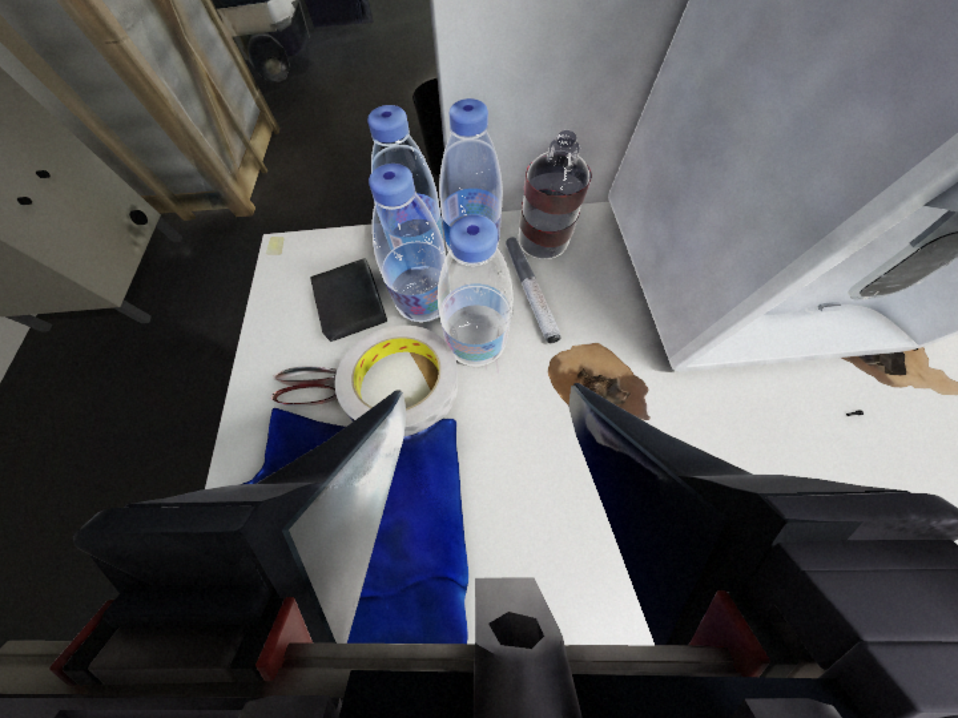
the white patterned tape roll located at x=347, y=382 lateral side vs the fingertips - Left.
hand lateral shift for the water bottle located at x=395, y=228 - Left by 6.4 centimetres.
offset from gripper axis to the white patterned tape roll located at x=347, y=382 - Left by 11.8 centimetres, then down by 9.0 centimetres.
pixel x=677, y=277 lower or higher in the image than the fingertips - Higher.
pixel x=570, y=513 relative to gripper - Right by 8.0 centimetres, then down by 17.8 centimetres, then forward by 8.4 centimetres.
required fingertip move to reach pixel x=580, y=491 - Right by 9.2 centimetres, then down by 16.7 centimetres, then forward by 9.8 centimetres.
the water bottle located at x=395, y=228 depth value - 25.6 centimetres.
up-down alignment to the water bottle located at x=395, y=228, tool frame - Up by 4.2 centimetres.
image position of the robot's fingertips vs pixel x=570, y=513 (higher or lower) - Higher.
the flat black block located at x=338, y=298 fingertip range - 28.9 centimetres.
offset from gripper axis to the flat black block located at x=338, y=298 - Left by 15.1 centimetres, then down by 4.0 centimetres.
